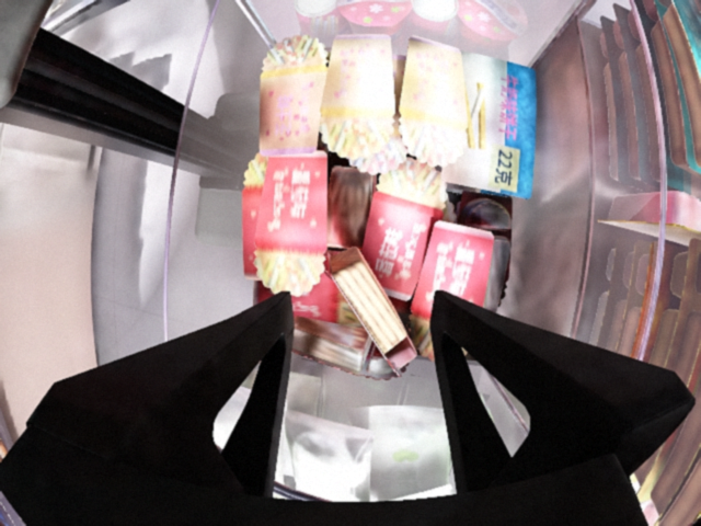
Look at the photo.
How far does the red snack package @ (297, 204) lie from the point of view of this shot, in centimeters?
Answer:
23.5 cm
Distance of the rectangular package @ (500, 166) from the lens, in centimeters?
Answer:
22.5 cm
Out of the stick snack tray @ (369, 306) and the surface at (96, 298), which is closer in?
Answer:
The stick snack tray @ (369, 306)
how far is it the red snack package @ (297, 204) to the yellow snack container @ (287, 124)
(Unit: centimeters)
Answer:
6.5 cm
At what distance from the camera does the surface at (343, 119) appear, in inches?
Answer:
8.9 in
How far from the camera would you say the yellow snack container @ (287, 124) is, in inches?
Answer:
9.1 in
